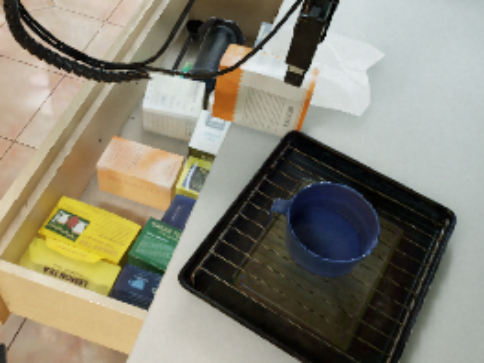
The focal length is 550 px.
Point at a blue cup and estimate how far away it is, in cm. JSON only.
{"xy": [340, 220], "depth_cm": 68.8}
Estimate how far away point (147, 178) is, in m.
0.895
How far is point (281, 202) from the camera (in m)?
0.649
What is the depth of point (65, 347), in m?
1.517
